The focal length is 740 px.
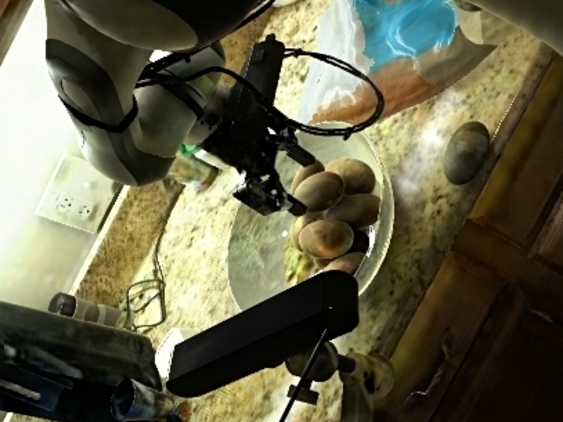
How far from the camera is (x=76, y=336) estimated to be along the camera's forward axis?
47.94 inches

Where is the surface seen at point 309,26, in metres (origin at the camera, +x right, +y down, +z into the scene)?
(0.049, -0.326, 1.300)

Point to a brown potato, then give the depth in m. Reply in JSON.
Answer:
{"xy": [320, 197], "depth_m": 0.956}

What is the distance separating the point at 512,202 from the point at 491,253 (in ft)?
0.31

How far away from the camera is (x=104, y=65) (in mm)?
548

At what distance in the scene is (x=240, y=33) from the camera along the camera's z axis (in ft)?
4.56

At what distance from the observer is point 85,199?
1359mm

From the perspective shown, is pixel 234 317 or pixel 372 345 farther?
pixel 372 345

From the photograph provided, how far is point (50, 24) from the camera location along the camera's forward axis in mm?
544

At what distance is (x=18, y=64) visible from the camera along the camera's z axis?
48.30 inches

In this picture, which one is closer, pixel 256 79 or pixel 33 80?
pixel 256 79

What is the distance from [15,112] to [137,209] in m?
0.29

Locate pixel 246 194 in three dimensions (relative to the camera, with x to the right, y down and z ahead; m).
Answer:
(-0.042, -0.020, 0.886)

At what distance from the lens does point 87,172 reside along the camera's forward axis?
1344 mm

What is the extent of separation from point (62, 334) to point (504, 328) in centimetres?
69.4

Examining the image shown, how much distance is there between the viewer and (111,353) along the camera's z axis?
1241 mm

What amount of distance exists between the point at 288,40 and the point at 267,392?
63.3cm
